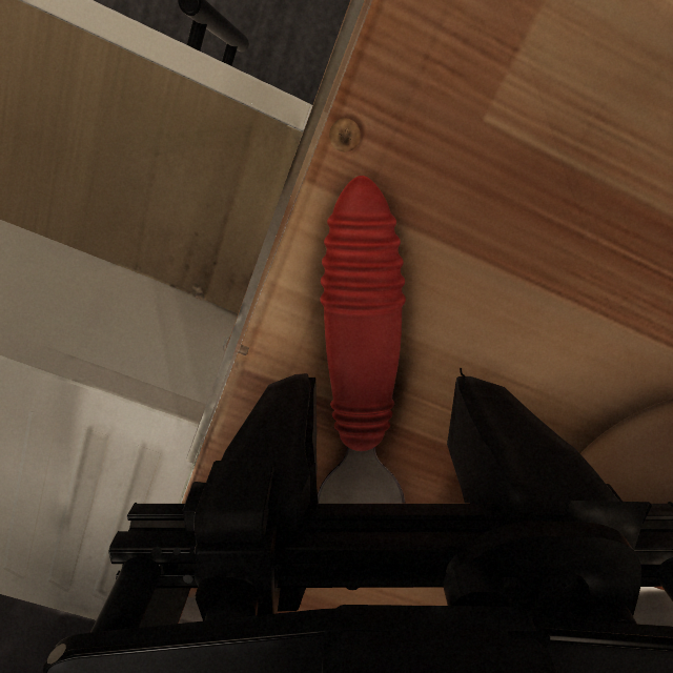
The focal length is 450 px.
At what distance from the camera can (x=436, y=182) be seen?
4.57 inches

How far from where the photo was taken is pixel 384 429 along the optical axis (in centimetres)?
13.8

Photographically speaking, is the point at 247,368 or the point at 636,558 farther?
the point at 247,368

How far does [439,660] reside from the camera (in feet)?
0.171

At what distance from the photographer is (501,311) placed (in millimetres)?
131

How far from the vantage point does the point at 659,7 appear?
0.100 metres

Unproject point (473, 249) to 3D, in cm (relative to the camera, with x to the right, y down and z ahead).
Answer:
(3.7, -2.4, 12.3)

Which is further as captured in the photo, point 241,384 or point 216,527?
point 241,384

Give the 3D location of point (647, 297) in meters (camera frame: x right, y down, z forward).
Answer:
(0.088, -0.011, 0.128)

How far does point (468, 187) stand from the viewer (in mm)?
116

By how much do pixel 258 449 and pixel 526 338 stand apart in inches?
3.47

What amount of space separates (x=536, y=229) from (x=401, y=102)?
0.049m

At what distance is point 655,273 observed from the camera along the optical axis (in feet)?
0.410

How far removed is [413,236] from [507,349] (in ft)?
0.150

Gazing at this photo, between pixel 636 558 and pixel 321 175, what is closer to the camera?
pixel 636 558

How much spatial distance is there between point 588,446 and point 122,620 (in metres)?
0.138

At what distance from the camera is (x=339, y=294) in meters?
0.118
